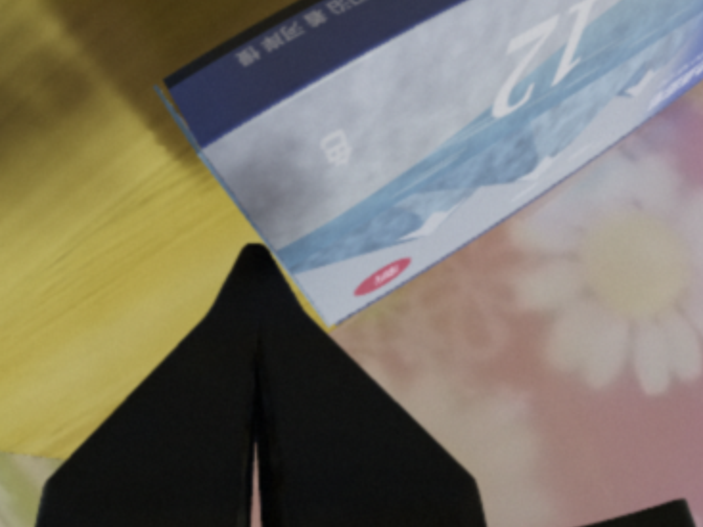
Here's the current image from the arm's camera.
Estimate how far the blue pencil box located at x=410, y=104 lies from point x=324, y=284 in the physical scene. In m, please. approximately 0.056 m
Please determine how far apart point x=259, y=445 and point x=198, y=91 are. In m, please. approximately 0.065 m
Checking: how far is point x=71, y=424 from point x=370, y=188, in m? approximately 0.299 m
